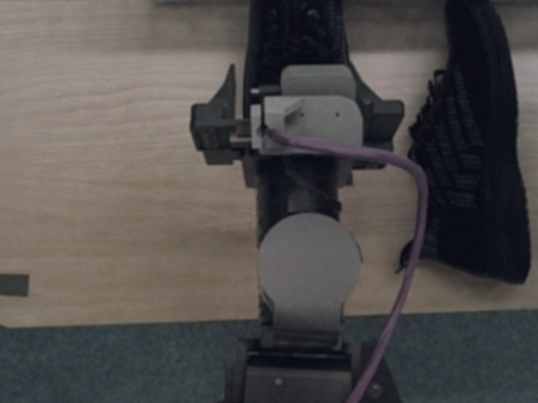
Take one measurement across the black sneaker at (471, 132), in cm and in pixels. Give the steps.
Physical size ≈ 9.8 cm
Endpoints: (411, 138), (518, 129)
Apparent size = √((518 - 411)² + (138 - 129)²) = 107 px
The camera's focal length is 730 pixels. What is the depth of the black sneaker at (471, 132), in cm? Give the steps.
Depth = focal length × physical size / apparent size = 730 × 9.8 / 107 = 66.9 cm
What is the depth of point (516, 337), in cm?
134.5
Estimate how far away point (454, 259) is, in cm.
65.9
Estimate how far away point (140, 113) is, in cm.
69.6
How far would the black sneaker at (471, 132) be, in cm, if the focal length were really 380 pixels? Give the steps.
Depth = focal length × physical size / apparent size = 380 × 9.8 / 107 = 34.8 cm
